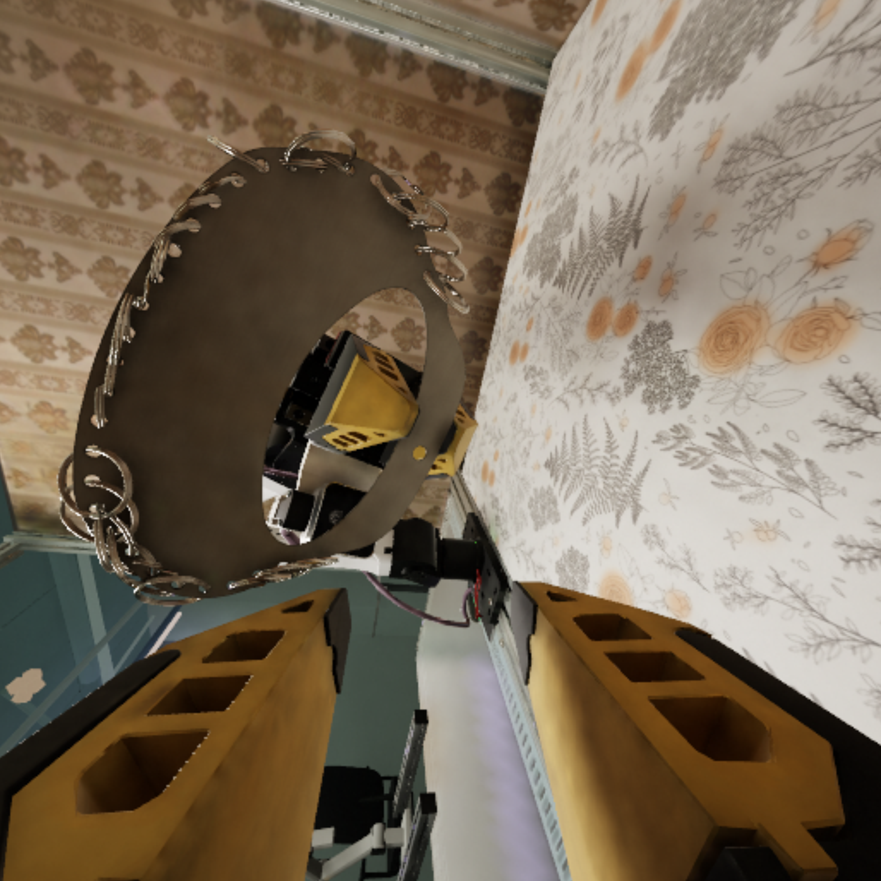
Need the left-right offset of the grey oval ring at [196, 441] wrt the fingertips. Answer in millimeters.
Close to 81 millimeters left.
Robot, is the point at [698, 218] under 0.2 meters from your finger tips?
no
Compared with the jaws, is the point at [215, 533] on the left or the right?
Left, that's it.
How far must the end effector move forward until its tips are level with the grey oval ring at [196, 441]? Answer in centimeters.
Approx. 4.6 centimeters.
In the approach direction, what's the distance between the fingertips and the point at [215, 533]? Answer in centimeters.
Close to 4.2 centimeters.
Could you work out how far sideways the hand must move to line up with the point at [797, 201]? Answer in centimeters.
My estimate is 19.0 centimeters right.
